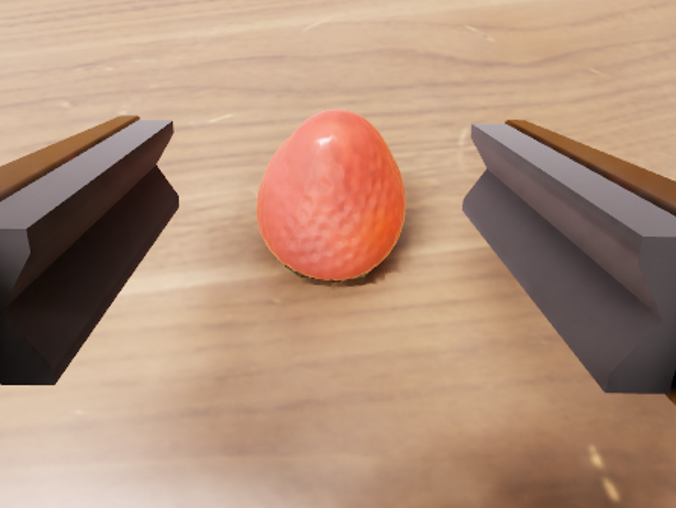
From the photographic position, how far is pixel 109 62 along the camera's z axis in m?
0.20

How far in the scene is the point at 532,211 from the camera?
0.10m

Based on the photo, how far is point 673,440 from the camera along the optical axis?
0.15m

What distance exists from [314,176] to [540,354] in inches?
3.16

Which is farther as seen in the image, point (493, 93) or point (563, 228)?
point (493, 93)

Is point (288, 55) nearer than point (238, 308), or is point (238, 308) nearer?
point (238, 308)

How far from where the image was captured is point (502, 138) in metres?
0.11

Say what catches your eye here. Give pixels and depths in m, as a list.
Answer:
- red strawberry [347, 219]: 0.137 m

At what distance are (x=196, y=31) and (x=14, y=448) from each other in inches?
6.18

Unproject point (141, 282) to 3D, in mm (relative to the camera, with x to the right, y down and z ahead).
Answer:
(-58, 8, 160)

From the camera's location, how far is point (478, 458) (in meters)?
0.14

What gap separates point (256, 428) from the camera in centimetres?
14.3

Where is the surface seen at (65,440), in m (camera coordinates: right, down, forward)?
(-0.069, 0.047, 0.140)

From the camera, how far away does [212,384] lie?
148mm

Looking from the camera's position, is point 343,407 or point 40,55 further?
point 40,55

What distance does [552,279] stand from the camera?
0.09 metres

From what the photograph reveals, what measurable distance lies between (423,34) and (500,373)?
0.13 m

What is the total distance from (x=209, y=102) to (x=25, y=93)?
0.07 metres
